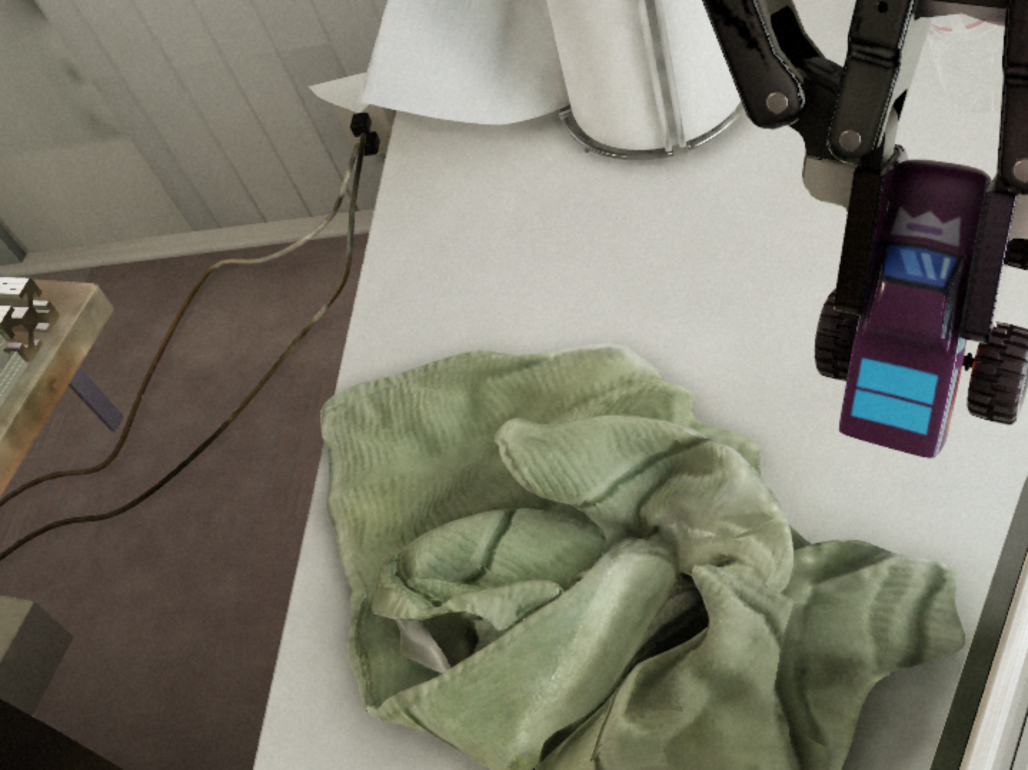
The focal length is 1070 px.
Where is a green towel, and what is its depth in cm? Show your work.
Position in the image: (501, 540)
Opposite edges: (472, 759), (715, 427)
Apparent span = sqrt((715 - 472)^2 + (759 - 427)^2) = 411 px
True span: about 19.9 cm
Distance from the camera = focal length * true span / apparent span = 1070 * 19.9 / 411 = 51.8 cm
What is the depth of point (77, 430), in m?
1.655
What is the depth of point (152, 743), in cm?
130.3
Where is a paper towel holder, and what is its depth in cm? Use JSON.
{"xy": [659, 9], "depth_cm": 63.4}
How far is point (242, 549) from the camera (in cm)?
146.4
